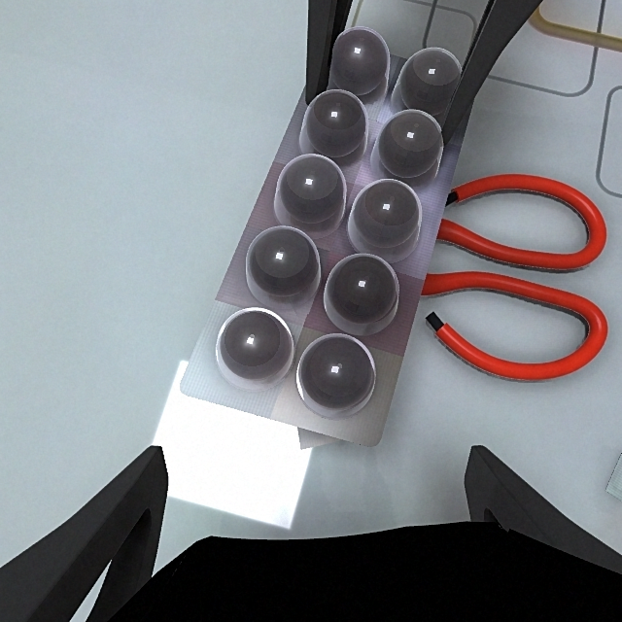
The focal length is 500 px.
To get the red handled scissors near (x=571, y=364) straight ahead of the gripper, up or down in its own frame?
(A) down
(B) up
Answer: A
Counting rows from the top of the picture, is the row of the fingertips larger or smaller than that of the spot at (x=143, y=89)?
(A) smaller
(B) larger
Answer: B
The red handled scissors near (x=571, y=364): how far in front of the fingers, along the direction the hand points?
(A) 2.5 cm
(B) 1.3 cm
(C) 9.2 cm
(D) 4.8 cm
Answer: C
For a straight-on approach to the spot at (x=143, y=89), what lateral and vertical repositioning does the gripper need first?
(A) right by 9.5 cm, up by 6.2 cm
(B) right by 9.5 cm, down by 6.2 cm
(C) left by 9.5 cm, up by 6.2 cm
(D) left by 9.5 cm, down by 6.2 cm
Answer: C
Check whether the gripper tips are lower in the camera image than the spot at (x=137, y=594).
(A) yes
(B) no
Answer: B
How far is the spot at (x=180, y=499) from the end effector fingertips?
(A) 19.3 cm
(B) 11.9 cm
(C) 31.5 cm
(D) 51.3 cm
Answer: B
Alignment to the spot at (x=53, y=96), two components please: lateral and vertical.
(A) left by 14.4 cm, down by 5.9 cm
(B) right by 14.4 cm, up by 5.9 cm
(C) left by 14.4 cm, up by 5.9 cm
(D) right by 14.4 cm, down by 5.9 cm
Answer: C
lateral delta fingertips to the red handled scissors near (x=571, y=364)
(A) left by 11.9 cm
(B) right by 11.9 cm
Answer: B
